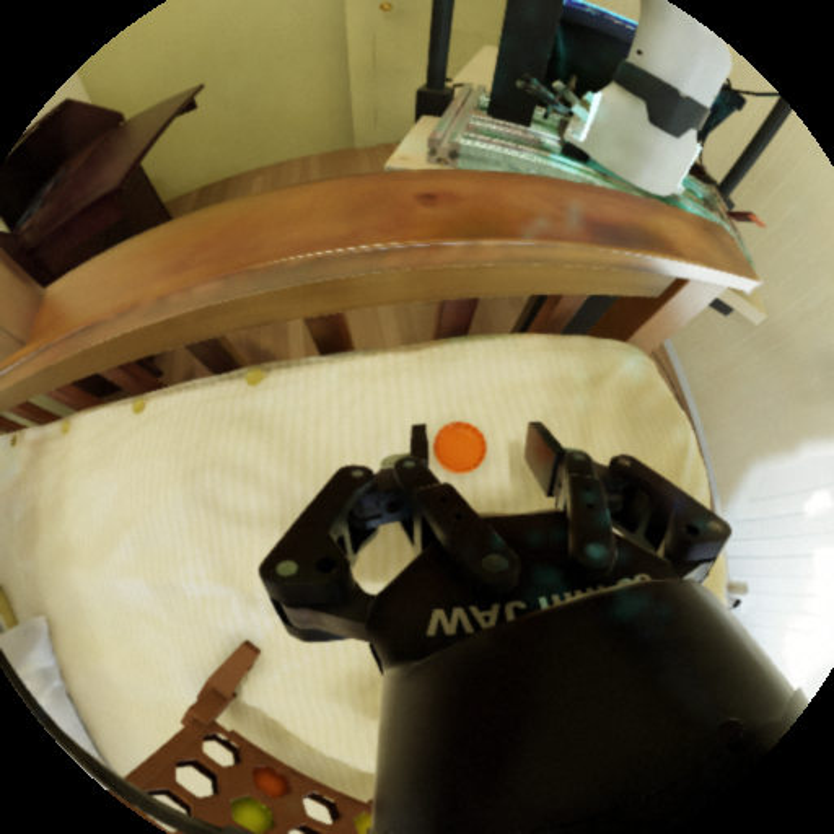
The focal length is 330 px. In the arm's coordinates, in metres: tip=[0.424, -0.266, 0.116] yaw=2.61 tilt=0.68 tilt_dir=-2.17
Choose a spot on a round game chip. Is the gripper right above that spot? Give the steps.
Round game chip: at (461, 455)
Where the gripper would land: (465, 451)
Error right in the picture ≈ -0.002 m
Error up in the picture ≈ -0.002 m
Picture right, in the arm's axes = (cos(yaw), sin(yaw)) = (cos(2.61), sin(2.61)) = (-0.862, 0.507)
Picture up, in the arm's axes = (-sin(yaw), cos(yaw)) = (-0.507, -0.862)
Move = error right · picture right + error up · picture up = -0.002 · (-0.862, 0.507) + (-0.002) · (-0.507, -0.862) = (0.003, 0.001) m
New position = tip + move = (0.424, -0.266) + (0.003, 0.001) = (0.427, -0.265) m
Length of the move = √(0.003² + 0.001²) = 0.003 m
Lined up (within 0.02 m)? 0.003 < 0.02, so yes
